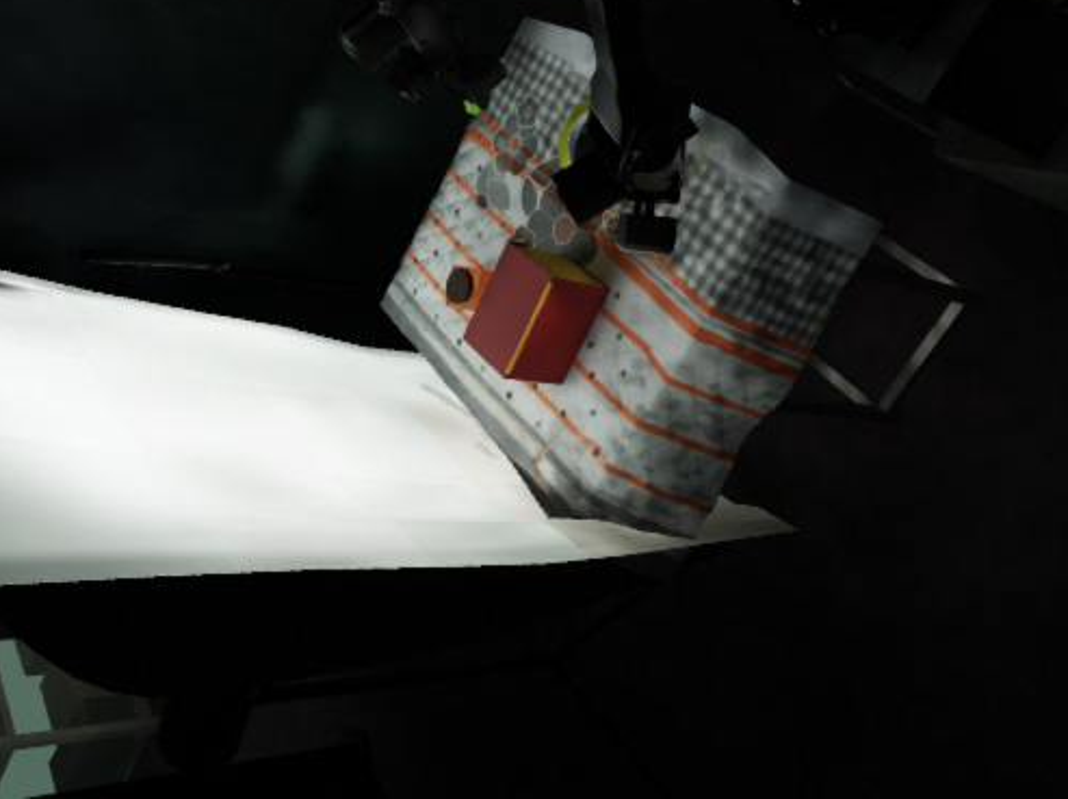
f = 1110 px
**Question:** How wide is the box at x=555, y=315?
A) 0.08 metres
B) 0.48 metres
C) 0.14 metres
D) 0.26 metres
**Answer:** C)

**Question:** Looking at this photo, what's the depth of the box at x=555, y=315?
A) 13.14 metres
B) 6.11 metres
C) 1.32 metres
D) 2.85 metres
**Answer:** C)

